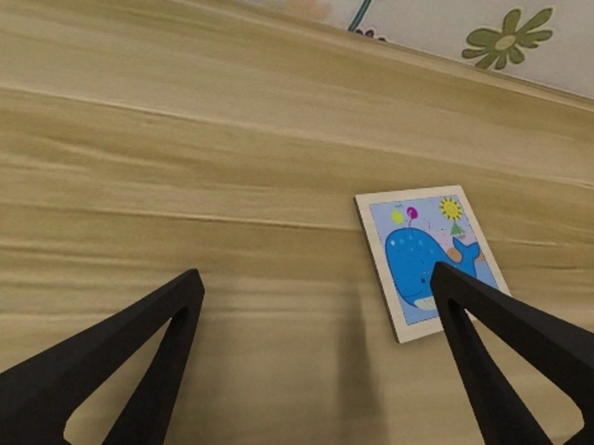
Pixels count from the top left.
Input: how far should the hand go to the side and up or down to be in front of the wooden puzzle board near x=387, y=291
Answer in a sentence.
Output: The lateral and vertical move bringing the gripper in line with the wooden puzzle board near x=387, y=291 is 51 millimetres to the right and 60 millimetres down.
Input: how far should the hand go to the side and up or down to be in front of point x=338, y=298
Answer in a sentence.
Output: The lateral and vertical move bringing the gripper in line with point x=338, y=298 is 17 millimetres to the right and 60 millimetres down.
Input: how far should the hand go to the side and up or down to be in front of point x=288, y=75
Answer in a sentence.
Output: The lateral and vertical move bringing the gripper in line with point x=288, y=75 is 23 millimetres to the left and 65 millimetres up.
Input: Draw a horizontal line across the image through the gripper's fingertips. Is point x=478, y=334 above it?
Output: No.
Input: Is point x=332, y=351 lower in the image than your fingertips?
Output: Yes.
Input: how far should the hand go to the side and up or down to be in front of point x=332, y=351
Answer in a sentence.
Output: The lateral and vertical move bringing the gripper in line with point x=332, y=351 is 11 millimetres to the right and 77 millimetres down.
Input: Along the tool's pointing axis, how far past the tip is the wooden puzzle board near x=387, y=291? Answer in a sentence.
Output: The wooden puzzle board near x=387, y=291 lies ahead of the gripper tips, along the gripper axis, by 44 millimetres.
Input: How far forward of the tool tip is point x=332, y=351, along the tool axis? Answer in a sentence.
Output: Projected onto the approach axis, the distance from the fingertips to point x=332, y=351 comes to 12 millimetres.
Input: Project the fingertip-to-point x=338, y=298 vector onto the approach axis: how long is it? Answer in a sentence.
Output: The approach-axis offset between the TCP and point x=338, y=298 is 39 millimetres.
